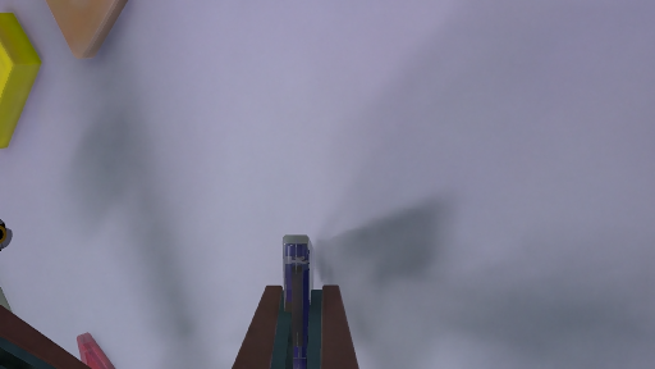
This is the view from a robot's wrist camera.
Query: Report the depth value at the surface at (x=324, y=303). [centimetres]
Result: around 18.8 centimetres
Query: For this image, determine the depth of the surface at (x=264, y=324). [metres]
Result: around 0.175 metres
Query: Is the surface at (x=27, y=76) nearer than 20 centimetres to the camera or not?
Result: no
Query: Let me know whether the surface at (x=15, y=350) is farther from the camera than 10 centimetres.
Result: yes
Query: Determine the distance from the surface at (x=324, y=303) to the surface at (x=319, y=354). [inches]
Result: around 1.0 inches
